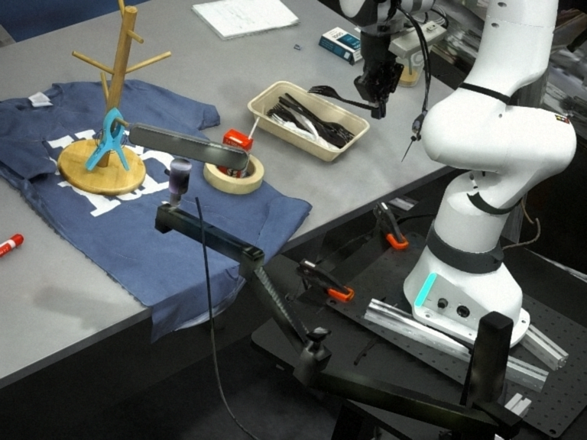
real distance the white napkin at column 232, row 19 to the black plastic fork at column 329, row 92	0.47 meters
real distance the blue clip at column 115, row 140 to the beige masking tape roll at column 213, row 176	0.21 meters
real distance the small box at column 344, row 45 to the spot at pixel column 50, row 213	0.95 meters
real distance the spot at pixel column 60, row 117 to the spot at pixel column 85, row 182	0.22 meters
